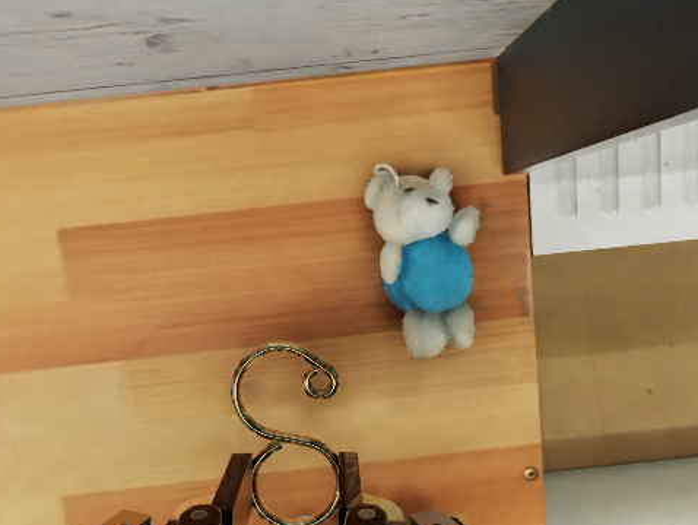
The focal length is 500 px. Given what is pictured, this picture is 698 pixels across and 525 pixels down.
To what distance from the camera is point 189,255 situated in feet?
0.698

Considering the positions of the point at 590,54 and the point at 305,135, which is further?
the point at 305,135

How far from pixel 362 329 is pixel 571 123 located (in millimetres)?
115

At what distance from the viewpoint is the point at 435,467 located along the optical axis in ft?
0.748

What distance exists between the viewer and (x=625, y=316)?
1.070ft

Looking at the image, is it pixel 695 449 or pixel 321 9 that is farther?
pixel 695 449

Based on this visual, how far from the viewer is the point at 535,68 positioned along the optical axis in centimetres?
17.6

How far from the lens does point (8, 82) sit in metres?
0.175

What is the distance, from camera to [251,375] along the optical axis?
22.0cm

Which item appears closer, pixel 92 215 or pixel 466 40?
pixel 466 40

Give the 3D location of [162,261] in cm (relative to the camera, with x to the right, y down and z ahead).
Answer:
(-8.1, -0.1, 21.3)

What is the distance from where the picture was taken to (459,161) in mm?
214

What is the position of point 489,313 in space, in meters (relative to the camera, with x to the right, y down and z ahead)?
(0.062, 0.023, 0.222)

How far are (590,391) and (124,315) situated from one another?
28.2 centimetres

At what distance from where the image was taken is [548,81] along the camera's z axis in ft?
0.548

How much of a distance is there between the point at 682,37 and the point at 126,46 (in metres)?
0.148

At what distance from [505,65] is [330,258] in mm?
105
